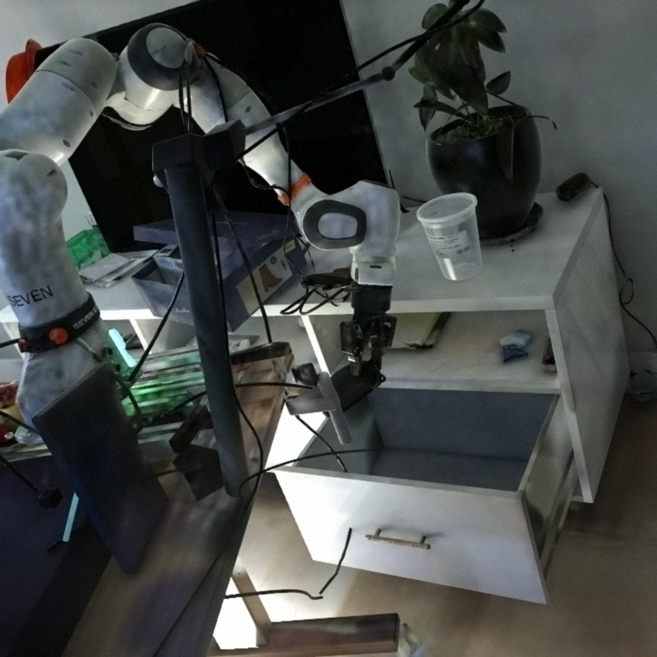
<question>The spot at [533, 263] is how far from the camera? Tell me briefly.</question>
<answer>Looking through the camera, the spot at [533, 263] is about 1.48 metres away.</answer>
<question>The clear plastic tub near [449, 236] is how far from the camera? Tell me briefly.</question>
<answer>Looking through the camera, the clear plastic tub near [449, 236] is about 1.46 metres away.</answer>
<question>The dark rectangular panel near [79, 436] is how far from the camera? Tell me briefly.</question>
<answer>Looking through the camera, the dark rectangular panel near [79, 436] is about 0.85 metres away.</answer>
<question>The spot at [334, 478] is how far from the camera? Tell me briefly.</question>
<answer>Looking through the camera, the spot at [334, 478] is about 1.48 metres away.</answer>
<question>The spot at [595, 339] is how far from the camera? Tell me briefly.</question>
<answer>Looking through the camera, the spot at [595, 339] is about 1.63 metres away.</answer>
